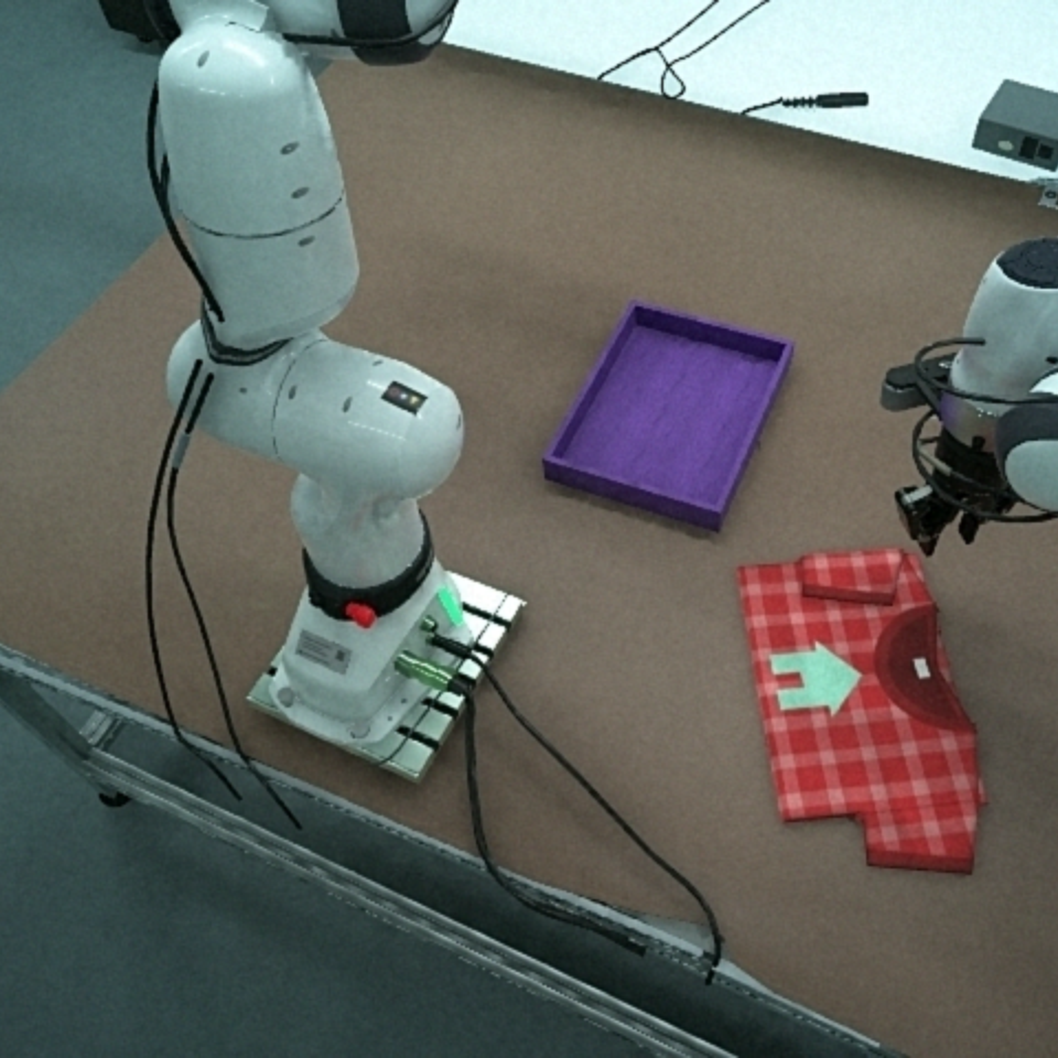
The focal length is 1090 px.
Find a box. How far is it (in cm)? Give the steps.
Location: (655, 426)
Endpoints: (584, 384), (760, 438)
Size in pixels = √((760 − 584)² + (438 − 384)²) = 184 px
Actual size ≈ 22.4 cm
Distance from the camera = focal length × actual size ÷ size in pixels = 1090 × 22.4 ÷ 184 = 132.7 cm
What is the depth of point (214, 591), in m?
1.225
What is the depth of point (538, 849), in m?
1.040
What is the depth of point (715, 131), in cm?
167.2
